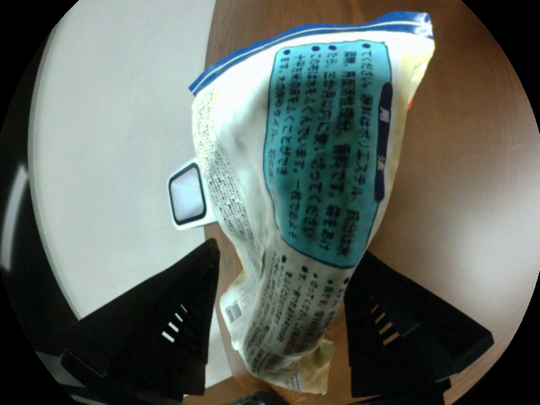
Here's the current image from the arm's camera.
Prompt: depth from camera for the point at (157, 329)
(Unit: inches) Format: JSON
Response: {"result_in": 1.5}

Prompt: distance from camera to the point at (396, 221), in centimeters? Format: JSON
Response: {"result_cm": 12.1}

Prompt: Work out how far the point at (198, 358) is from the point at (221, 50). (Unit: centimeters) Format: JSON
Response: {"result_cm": 42.0}

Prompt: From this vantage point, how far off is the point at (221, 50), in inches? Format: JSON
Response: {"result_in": 10.8}

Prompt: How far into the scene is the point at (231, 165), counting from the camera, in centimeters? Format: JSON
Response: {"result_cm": 7.6}

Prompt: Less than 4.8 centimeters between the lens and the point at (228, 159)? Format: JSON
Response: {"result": false}

